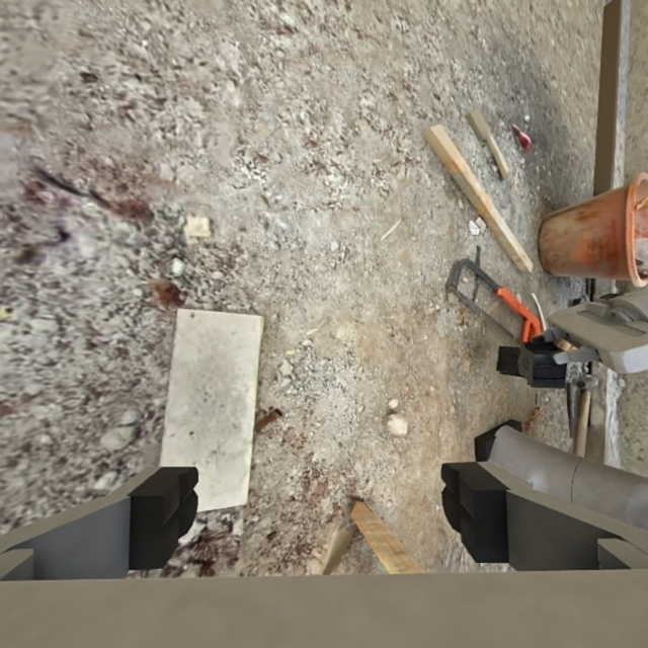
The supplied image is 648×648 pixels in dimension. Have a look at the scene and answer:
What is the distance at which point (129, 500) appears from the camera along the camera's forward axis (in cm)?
6.2

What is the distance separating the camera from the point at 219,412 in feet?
1.02

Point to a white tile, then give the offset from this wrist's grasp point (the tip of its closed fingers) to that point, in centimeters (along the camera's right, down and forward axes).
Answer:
(208, 357), offset (-14.1, -1.1, 22.6)

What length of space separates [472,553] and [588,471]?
2.118 feet

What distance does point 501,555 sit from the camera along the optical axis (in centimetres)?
6.3

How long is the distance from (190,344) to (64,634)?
0.30 m

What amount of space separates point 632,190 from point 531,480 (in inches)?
27.66

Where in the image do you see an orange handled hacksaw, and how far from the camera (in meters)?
(528, 321), 0.693 meters

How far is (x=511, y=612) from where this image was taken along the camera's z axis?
27 mm

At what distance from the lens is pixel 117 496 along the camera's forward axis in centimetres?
6.2

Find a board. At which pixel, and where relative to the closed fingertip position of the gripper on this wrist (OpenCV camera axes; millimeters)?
(478, 128), offset (361, -509, 503)

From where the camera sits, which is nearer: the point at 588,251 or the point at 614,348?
the point at 614,348

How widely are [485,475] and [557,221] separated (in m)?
0.97

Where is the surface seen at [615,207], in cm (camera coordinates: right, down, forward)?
(71.4, -28.7, 61.6)

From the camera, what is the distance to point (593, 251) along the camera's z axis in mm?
652

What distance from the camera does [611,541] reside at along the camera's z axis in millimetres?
46

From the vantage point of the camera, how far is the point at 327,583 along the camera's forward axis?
31 mm

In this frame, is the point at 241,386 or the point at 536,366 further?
the point at 536,366

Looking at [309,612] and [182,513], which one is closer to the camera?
[309,612]

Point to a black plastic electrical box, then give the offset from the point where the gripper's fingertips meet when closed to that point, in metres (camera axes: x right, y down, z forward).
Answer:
(537, 372), offset (0.373, 0.032, 0.356)

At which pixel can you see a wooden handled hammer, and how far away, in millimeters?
(581, 416), 859 millimeters

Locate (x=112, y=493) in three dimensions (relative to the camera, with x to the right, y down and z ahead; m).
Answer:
(-0.053, 0.043, 0.063)

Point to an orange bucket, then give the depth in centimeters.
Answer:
(586, 239), 65.7 centimeters
